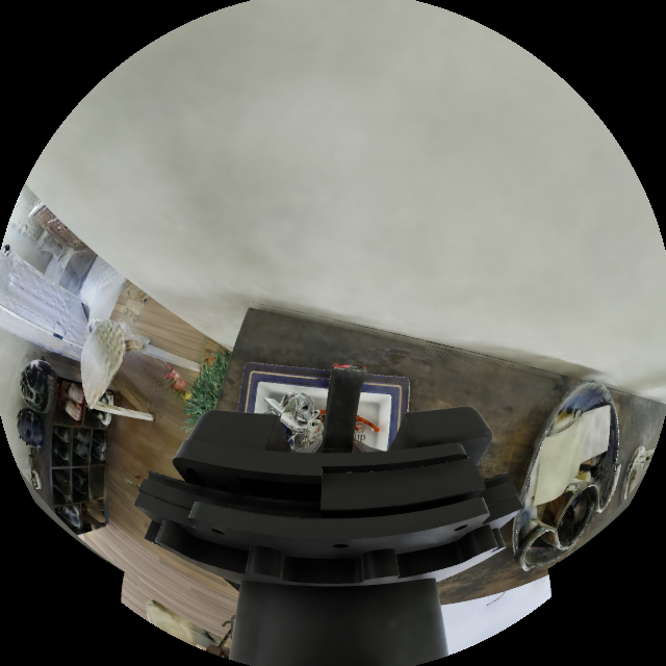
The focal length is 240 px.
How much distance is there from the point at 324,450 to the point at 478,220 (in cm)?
16.0

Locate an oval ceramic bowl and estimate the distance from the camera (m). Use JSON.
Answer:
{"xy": [578, 404], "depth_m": 0.199}

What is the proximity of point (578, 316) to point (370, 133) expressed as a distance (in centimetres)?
20.5

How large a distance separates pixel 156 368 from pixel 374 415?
1267 mm

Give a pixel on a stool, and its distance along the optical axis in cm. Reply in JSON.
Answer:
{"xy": [94, 370], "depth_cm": 52.8}

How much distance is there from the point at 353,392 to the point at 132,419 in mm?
1440

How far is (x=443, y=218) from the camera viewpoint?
0.325 feet

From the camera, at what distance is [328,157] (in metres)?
0.084

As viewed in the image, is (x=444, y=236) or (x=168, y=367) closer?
(x=444, y=236)

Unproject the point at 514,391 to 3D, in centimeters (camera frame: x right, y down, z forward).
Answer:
(23.1, 7.5, 23.2)

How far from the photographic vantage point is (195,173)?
0.323ft

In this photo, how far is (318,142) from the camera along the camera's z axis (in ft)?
0.252

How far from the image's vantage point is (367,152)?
7.7 centimetres

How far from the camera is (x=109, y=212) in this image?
13.9 centimetres

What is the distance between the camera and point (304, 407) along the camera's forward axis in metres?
0.203

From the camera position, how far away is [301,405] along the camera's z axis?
0.667 ft

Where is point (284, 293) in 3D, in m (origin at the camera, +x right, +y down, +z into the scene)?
(-0.049, -0.039, 0.233)

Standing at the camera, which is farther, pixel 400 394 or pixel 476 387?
pixel 476 387

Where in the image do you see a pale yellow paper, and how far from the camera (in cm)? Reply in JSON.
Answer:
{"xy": [566, 447], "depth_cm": 17.0}
